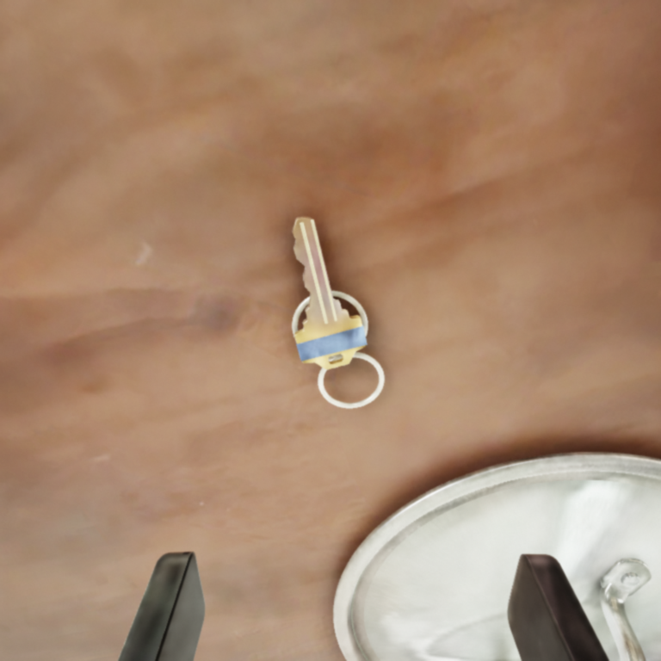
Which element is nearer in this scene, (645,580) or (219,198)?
(219,198)

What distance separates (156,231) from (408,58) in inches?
3.45

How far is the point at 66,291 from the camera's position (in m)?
0.16

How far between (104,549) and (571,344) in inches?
8.34

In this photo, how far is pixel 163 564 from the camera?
93mm

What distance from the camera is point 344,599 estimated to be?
208 millimetres

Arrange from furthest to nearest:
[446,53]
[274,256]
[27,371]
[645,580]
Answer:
[645,580], [27,371], [274,256], [446,53]

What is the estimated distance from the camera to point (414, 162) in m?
0.14

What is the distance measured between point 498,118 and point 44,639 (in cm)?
31.3

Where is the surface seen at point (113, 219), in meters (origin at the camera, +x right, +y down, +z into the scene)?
(-0.067, -0.034, 0.145)

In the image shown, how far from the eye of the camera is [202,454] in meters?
0.19

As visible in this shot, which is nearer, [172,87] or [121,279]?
[172,87]

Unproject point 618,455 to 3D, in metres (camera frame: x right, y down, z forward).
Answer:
(0.103, 0.045, 0.170)

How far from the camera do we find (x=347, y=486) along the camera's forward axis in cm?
19.1

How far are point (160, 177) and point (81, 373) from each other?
7.9cm

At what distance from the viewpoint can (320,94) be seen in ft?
0.42

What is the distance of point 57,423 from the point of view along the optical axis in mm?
181

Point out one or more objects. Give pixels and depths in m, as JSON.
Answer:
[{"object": "small metal key", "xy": [324, 337], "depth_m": 0.152}]
